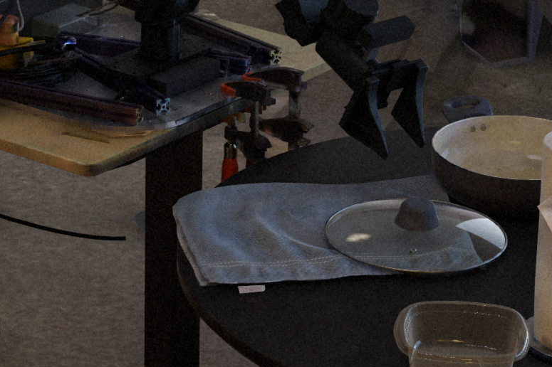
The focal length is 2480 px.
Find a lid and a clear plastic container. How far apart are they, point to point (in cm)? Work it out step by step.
Lid: at (397, 244), depth ~ 354.9 cm
Clear plastic container: at (466, 348), depth ~ 330.7 cm
Difference in the image plane ~ 15.9 cm
Depth difference = 354.9 - 330.7 = 24.2 cm
Straight-line distance = sqrt(difference in the image plane**2 + depth difference**2) = sqrt(15.9**2 + 24.2**2) = 29.0 cm
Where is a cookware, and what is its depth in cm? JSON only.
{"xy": [468, 149], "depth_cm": 390.6}
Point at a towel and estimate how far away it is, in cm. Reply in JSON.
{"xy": [286, 239], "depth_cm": 359.3}
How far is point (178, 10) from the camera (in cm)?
392.6
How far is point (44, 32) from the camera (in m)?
4.16
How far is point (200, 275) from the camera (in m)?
3.49
